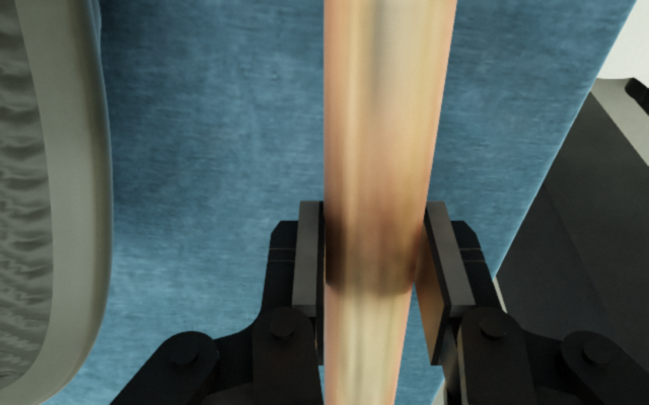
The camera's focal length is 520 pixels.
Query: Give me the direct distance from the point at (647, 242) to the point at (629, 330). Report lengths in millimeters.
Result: 123 mm
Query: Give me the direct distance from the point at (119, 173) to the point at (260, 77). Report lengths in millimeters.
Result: 86 mm
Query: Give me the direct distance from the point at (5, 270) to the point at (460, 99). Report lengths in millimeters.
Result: 180 mm
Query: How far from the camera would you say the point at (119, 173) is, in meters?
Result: 0.247 m
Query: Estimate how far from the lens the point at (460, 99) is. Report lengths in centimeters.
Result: 21.9 cm
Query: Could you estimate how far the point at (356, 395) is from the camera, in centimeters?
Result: 16.3 cm
